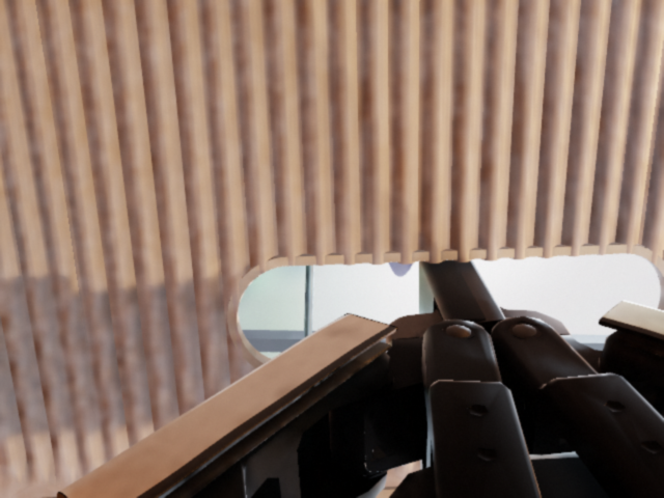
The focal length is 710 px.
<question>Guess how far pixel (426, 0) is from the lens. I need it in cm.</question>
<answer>14.1 centimetres</answer>
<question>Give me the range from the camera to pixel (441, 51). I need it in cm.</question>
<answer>14.3 centimetres</answer>
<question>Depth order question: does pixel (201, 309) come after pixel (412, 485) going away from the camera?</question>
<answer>Yes</answer>
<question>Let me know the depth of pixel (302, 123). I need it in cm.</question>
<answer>14.9 centimetres</answer>
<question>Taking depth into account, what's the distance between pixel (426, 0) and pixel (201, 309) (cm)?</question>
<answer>8.2 centimetres</answer>
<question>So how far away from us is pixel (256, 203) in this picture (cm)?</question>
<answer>15.2 centimetres</answer>
